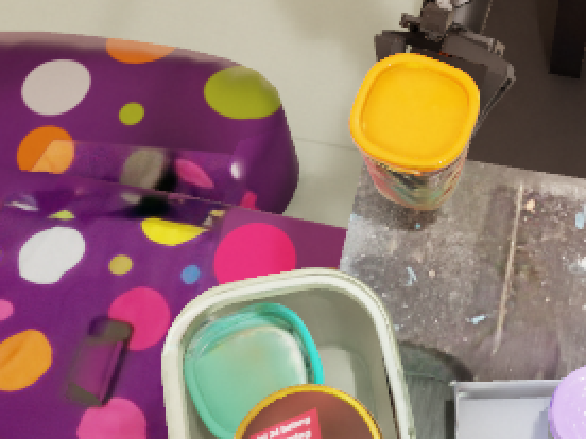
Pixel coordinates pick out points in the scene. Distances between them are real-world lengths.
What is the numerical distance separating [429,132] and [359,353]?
0.879ft

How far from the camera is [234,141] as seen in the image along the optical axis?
6.486 ft

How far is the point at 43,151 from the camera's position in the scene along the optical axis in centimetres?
200.5

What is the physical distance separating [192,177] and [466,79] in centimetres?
83.7

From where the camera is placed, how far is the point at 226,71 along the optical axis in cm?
205.7

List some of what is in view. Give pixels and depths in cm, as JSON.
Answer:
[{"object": "floral box", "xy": [423, 194], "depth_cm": 123.7}]

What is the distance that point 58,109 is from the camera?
6.652ft

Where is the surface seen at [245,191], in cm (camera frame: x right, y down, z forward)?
(-7.7, -4.5, 202.5)

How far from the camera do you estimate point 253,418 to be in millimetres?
1044

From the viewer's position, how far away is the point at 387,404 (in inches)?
47.56

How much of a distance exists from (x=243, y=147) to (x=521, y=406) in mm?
828

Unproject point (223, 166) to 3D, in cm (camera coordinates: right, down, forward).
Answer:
(-10.9, -8.5, 196.9)

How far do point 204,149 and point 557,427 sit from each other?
95.8 centimetres

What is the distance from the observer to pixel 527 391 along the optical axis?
1.261 metres

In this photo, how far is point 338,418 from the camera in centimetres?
103.5
